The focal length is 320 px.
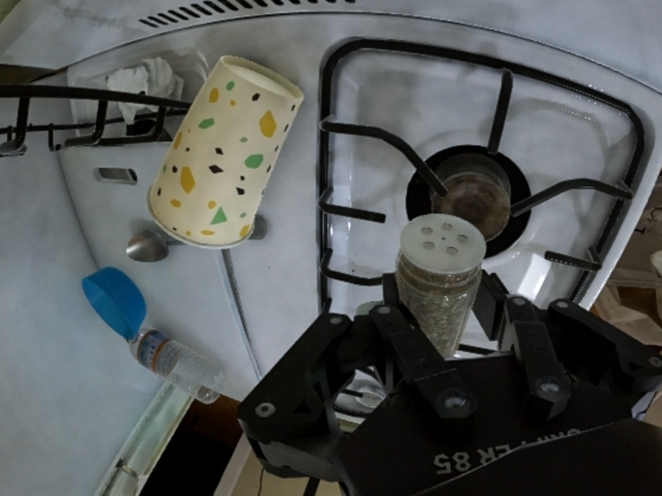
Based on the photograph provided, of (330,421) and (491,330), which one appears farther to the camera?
(491,330)

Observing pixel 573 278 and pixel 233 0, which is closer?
pixel 233 0

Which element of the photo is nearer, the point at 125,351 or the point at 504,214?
the point at 504,214

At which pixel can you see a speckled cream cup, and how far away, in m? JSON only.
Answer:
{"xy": [241, 113], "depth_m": 0.167}

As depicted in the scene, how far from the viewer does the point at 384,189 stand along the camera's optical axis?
0.26 meters

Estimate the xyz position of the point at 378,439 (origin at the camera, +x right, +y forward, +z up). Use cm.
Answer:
(1.0, 6.7, -4.5)

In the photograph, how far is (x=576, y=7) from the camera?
0.08 metres

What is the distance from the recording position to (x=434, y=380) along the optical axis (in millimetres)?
74

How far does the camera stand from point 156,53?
22.7 cm

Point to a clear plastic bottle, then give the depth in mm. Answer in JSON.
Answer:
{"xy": [196, 374], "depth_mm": 414}

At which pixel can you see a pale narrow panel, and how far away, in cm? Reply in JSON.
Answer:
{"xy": [155, 437], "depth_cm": 57.0}

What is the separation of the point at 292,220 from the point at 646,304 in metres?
0.68

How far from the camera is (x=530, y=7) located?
99 millimetres

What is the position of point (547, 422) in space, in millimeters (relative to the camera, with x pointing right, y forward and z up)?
(53, 59, -44)

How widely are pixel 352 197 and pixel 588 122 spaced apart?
19.7 cm

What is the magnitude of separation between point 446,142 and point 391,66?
0.07 metres

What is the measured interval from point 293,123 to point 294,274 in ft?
0.47

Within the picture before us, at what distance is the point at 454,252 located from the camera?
0.424 feet

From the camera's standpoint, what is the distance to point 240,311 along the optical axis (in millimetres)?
415

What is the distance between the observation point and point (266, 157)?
196 mm

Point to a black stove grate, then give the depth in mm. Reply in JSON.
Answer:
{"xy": [325, 256], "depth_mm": 271}
